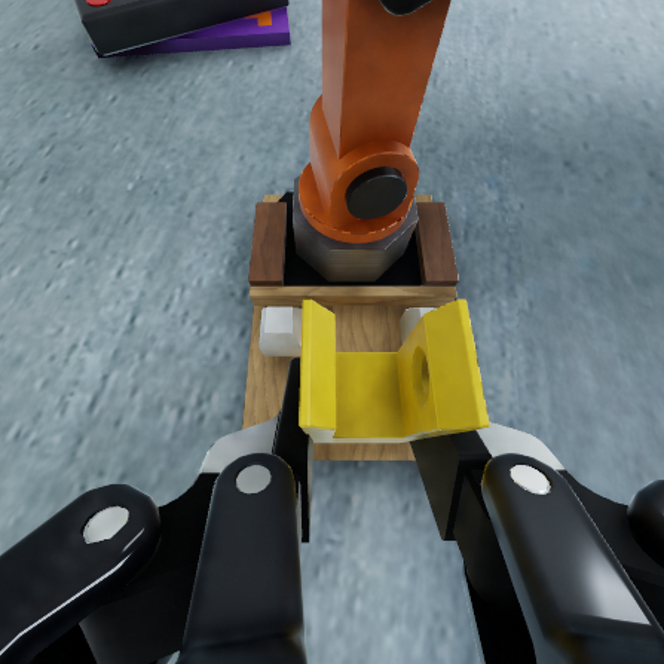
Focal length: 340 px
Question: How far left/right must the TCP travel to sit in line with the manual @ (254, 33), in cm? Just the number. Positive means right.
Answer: -5.0

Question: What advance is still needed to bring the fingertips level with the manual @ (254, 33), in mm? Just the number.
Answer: 155

